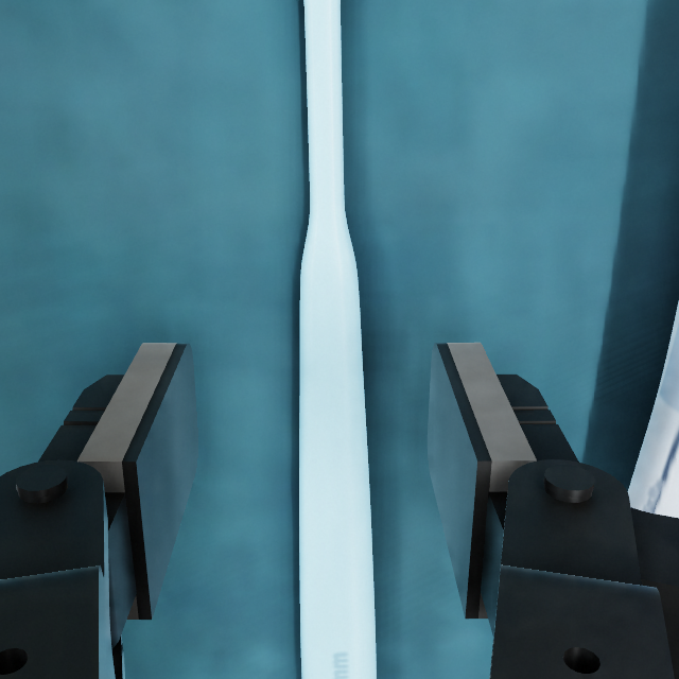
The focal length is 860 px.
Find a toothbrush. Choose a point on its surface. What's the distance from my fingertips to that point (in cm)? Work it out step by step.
Where the fingertips would meet: pixel (312, 416), depth ≈ 12.8 cm
Toothbrush: pixel (345, 534), depth ≈ 16.2 cm
Forward = object depth - fingertip depth = 16.2 - 12.8 = 3.4 cm
Right of the fingertips ≈ 0.6 cm
Down from the fingertips ≈ 2.5 cm
Total distance = √(forward² + right² + down²) = √(3.4² + 0.6² + 2.5²) = 4.3 cm
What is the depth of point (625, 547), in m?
0.079
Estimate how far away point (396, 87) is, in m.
0.138
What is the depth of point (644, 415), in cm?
16.3
